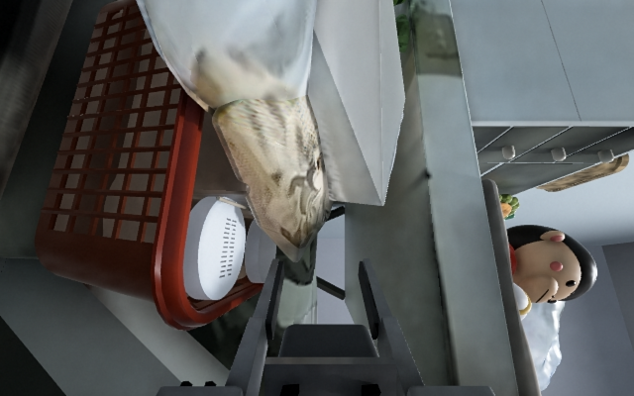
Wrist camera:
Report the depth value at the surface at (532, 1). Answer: 21.0 cm
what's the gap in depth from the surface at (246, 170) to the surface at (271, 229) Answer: 2.9 cm
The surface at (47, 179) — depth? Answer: 12.3 cm
